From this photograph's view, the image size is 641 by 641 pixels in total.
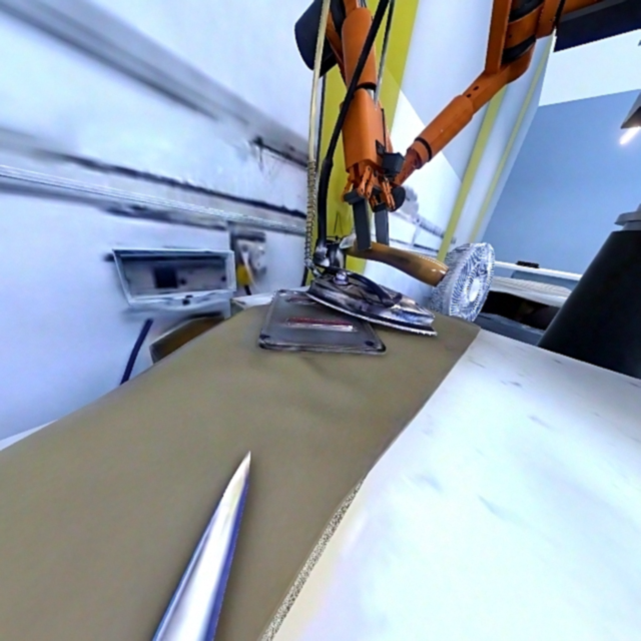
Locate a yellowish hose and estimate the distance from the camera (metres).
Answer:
(324, 24), 0.213 metres

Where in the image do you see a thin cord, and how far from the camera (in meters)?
(388, 27), 0.253 meters

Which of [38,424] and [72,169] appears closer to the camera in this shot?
[72,169]

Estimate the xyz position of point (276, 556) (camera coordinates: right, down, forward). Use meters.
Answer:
(-0.019, 0.103, 0.089)

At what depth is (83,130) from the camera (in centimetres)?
26.7

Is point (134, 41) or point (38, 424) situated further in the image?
point (38, 424)

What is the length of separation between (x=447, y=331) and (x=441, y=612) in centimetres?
32.8

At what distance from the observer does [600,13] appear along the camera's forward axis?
336mm

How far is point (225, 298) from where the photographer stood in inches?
19.30

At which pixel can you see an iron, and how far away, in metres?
(331,281), 0.349 metres

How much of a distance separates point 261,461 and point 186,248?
42.0 cm

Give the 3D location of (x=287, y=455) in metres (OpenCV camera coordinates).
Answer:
(-0.021, 0.085, 0.128)

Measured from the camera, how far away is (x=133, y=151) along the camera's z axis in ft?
1.001

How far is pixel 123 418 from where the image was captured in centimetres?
13.6

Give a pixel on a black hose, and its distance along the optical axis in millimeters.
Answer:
(323, 205), 334 millimeters

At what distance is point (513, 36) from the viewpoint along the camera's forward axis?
1.326 ft

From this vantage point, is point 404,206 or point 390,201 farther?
point 404,206

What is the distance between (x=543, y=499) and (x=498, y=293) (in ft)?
4.488

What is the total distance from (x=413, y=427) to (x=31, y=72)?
1.793 feet

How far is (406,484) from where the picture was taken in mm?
123

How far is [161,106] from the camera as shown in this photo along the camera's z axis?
31.1cm
